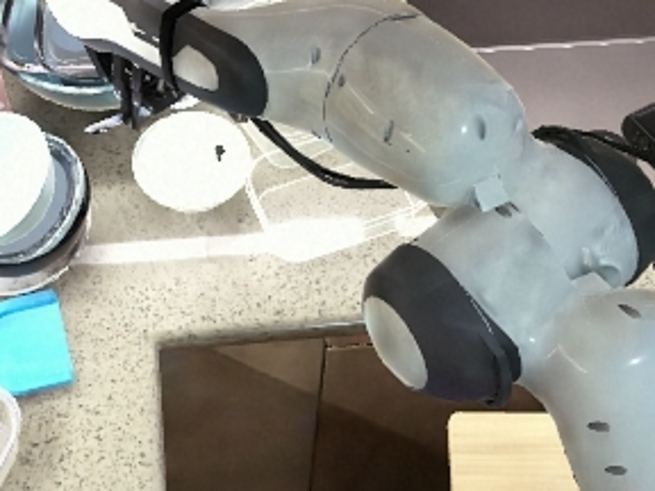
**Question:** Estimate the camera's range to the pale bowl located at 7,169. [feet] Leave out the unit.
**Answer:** 4.4

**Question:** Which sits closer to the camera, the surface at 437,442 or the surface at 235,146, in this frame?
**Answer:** surface at 235,146

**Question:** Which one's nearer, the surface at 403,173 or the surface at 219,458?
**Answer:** surface at 403,173

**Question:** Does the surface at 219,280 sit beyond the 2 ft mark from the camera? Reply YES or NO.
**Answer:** YES

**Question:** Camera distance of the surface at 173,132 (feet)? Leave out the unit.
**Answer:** 4.6

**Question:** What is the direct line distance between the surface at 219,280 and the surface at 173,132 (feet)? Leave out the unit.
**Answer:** 0.6

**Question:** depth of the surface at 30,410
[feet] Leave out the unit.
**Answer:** 4.2

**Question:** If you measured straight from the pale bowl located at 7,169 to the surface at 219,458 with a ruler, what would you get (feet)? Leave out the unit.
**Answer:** 1.8

